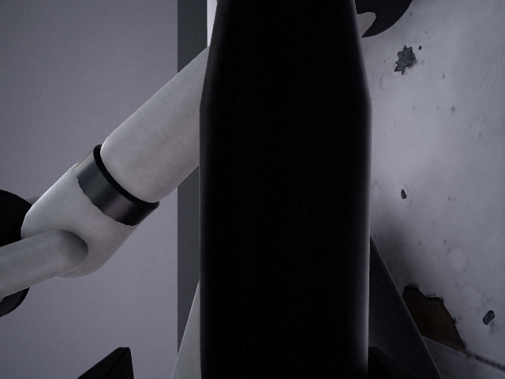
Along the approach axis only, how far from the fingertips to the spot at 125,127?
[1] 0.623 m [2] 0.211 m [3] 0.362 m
2
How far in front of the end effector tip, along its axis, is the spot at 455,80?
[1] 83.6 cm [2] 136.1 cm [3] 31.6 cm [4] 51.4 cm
3
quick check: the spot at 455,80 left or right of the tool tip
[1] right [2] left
1
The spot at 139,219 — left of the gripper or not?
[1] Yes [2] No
1
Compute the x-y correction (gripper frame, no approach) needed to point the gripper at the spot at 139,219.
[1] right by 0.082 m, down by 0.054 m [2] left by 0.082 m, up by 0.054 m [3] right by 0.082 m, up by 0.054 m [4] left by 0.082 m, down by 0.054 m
4
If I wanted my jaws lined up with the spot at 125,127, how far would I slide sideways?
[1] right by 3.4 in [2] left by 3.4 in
2
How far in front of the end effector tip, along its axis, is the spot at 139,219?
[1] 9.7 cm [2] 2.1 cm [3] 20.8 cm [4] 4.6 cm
3
